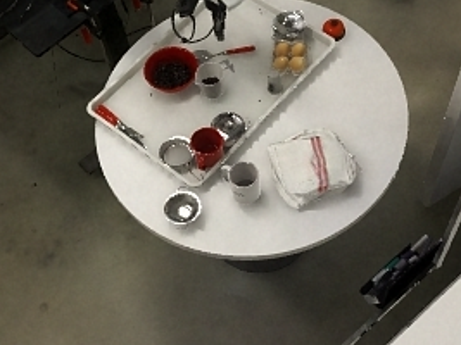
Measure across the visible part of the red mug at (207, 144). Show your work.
Physical span ≈ 11.1 cm
Opposite edges: (201, 127), (215, 165)
Span in the image = √((215 - 201)² + (165 - 127)²) = 40 px
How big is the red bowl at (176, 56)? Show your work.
Physical span ≈ 15.9 cm
Opposite edges: (143, 69), (196, 69)
Span in the image = 196 - 143 = 53 px
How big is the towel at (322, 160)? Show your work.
Physical span ≈ 18.5 cm
Opposite edges: (281, 174), (346, 153)
Span in the image = √((346 - 281)² + (174 - 153)²) = 68 px
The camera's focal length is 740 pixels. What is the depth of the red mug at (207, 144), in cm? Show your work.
Distance = focal length · physical span / span in the image = 740 · 11.1 / 40 = 205.3 cm
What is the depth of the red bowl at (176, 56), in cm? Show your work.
Distance = focal length · physical span / span in the image = 740 · 15.9 / 53 = 222.0 cm
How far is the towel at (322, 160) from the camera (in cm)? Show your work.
Distance = focal length · physical span / span in the image = 740 · 18.5 / 68 = 201.3 cm
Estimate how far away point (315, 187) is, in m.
1.969
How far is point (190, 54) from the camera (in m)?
2.203
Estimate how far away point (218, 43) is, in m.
2.282
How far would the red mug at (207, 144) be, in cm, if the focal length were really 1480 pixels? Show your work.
Distance = focal length · physical span / span in the image = 1480 · 11.1 / 40 = 410.7 cm
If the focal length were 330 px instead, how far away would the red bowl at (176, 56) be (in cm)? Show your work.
Distance = focal length · physical span / span in the image = 330 · 15.9 / 53 = 99.0 cm
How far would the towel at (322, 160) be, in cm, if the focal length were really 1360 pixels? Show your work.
Distance = focal length · physical span / span in the image = 1360 · 18.5 / 68 = 370.0 cm
